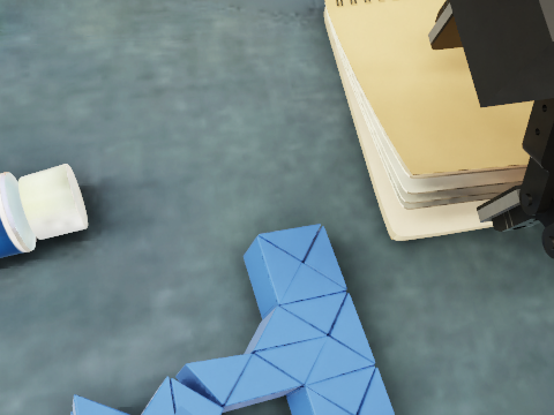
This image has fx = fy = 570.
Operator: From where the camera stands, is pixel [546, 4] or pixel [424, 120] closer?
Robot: Pixel [546, 4].
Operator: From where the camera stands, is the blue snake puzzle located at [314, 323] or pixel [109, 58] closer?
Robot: The blue snake puzzle located at [314, 323].
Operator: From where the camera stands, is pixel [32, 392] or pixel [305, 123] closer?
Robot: Pixel [32, 392].
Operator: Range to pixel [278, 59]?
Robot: Approx. 32.1cm.
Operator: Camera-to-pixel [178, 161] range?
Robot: Approx. 29.1cm.
